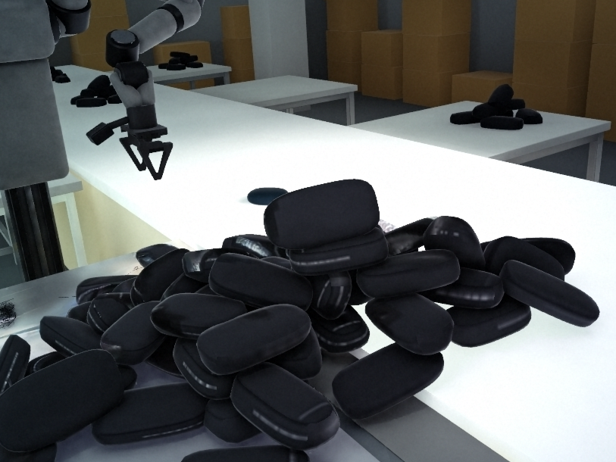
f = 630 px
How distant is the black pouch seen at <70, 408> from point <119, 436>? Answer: 6.5 cm
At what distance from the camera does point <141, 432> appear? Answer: 73.9 cm
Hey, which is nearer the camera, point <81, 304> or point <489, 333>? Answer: point <489, 333>
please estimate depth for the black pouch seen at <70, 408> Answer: 72.7 cm
